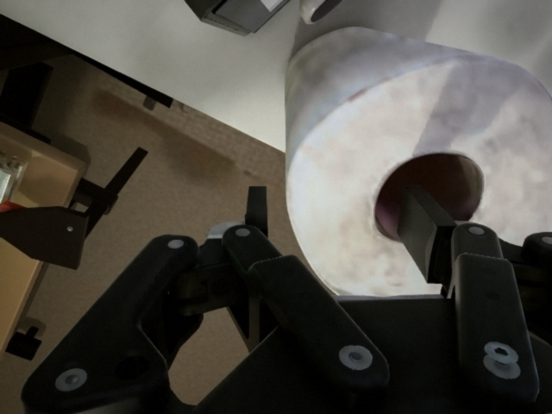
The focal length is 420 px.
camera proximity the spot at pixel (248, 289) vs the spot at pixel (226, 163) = The spot at pixel (248, 289)
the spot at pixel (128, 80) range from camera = 104.4 centimetres
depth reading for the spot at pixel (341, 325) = 7.9 centimetres
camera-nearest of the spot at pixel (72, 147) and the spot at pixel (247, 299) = The spot at pixel (247, 299)
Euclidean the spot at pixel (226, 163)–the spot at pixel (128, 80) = 34.9 centimetres
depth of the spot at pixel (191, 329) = 11.9 centimetres
